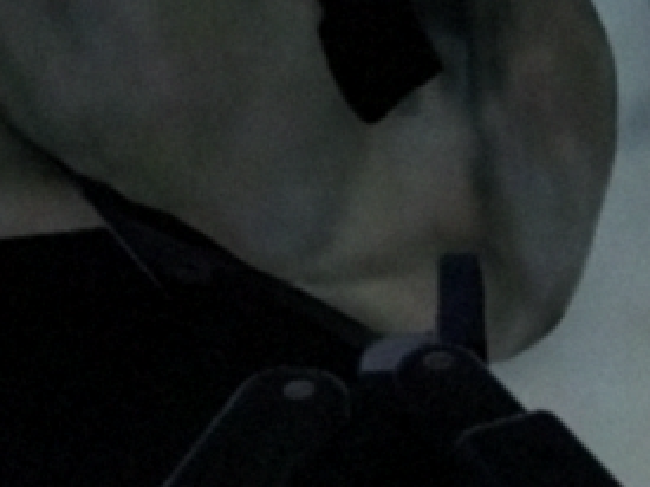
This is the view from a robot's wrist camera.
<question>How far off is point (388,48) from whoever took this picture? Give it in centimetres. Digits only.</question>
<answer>23.3</answer>
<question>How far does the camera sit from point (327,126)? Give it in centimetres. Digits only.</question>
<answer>22.3</answer>
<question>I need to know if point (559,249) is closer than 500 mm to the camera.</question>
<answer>yes</answer>
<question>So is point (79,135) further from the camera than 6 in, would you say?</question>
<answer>yes</answer>
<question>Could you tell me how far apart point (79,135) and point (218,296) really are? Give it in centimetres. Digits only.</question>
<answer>5.6</answer>
